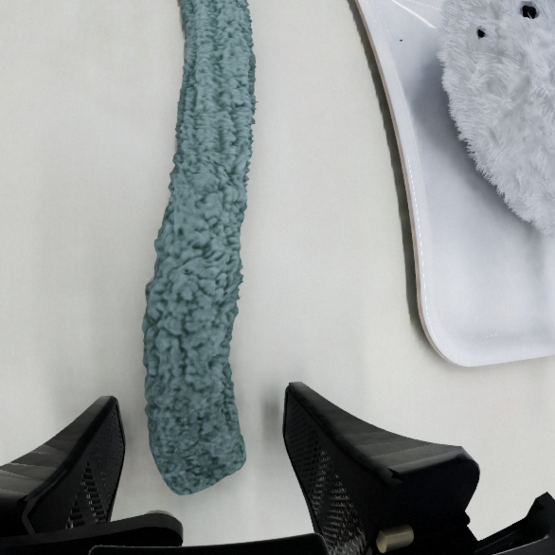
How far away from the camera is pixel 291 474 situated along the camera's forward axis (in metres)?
0.143

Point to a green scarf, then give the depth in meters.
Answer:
(210, 141), 0.135 meters

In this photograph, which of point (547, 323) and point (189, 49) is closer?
point (189, 49)

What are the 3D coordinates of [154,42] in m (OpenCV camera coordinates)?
(-0.059, -0.130, 0.159)

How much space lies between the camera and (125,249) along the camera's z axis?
14.2 centimetres

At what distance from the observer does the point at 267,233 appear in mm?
155

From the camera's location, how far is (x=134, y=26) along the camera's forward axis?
158 mm

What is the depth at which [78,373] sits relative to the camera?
0.131m

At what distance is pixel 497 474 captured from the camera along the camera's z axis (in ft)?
0.546

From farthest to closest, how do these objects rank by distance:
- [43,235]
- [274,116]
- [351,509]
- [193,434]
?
[274,116] > [43,235] > [193,434] > [351,509]

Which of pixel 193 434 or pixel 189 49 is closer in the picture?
pixel 193 434

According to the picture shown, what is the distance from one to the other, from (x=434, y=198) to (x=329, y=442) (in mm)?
141

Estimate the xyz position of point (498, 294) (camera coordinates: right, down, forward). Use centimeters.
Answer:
(12.2, 0.6, 17.4)

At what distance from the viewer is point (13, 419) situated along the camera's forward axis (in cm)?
12.1

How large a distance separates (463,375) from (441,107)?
14.8cm

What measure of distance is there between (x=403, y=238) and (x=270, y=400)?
0.322ft

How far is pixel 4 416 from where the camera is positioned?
0.395 feet

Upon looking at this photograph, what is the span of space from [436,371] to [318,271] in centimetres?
7.8
